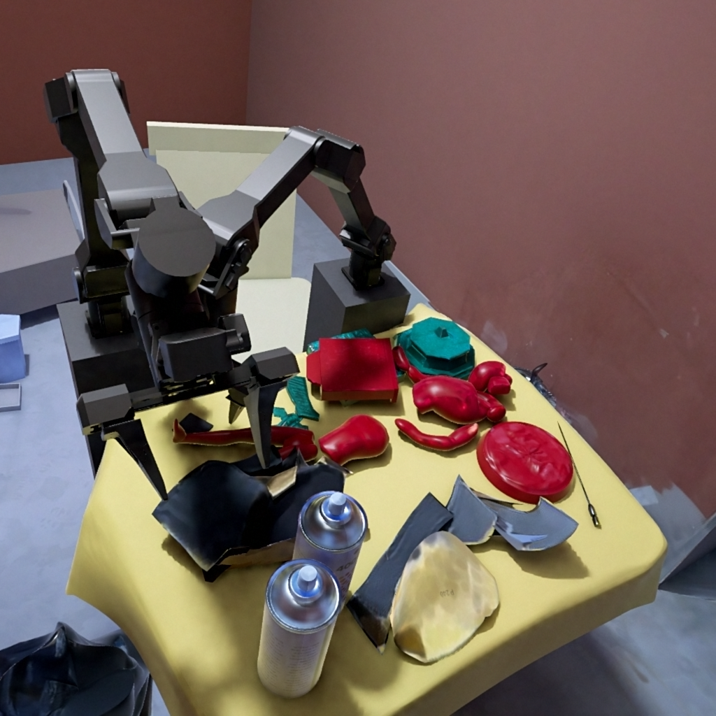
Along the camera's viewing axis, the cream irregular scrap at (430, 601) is 72.7 centimeters out.
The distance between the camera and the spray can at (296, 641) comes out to 54.6 centimeters.
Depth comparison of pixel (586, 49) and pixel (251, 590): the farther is pixel (586, 49).
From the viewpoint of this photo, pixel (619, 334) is 154.2 centimeters away.
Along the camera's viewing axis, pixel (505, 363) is 108.0 centimeters out.
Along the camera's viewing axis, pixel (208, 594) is 70.2 centimeters out.
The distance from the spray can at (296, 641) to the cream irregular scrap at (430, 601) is 23.0 centimeters.
